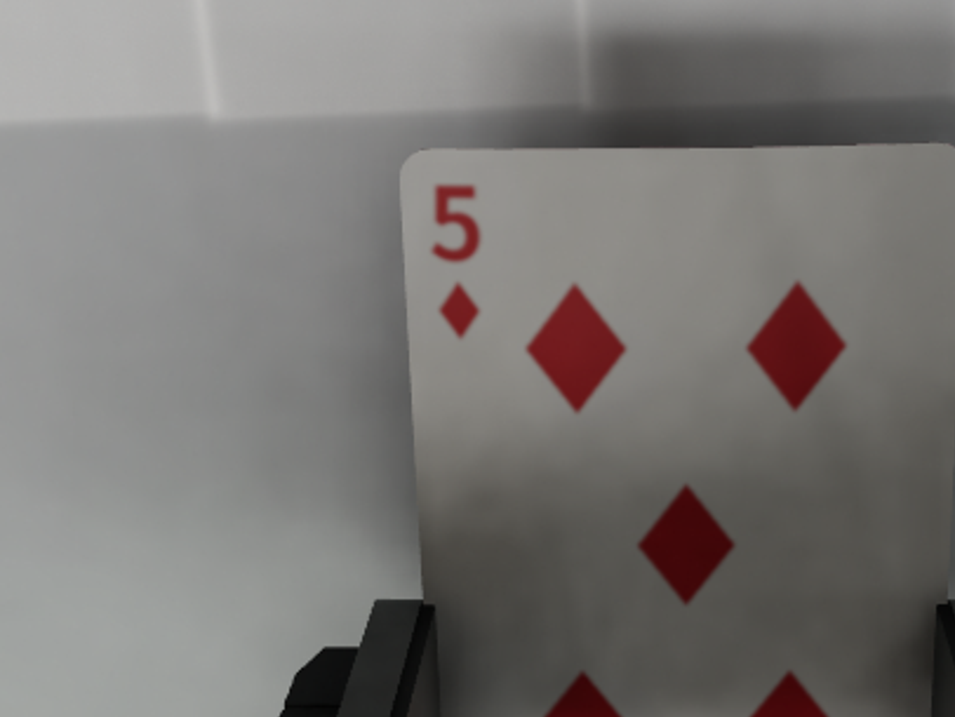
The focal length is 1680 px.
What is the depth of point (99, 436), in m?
0.20
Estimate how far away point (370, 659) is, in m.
0.17
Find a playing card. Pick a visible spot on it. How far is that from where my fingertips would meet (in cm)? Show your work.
Where the fingertips would meet: at (685, 690), depth ~ 18.1 cm
Playing card: at (680, 626), depth ~ 17.7 cm
Ahead = object depth - fingertip depth = 17.7 - 18.1 = -0.4 cm
Right of the fingertips ~ -0.1 cm
Down from the fingertips ~ -0.8 cm
Straight-line distance = sqrt(ahead**2 + right**2 + down**2) = sqrt((-0.4)**2 + (-0.1)**2 + (-0.8)**2) = 0.9 cm
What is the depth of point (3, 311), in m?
0.20
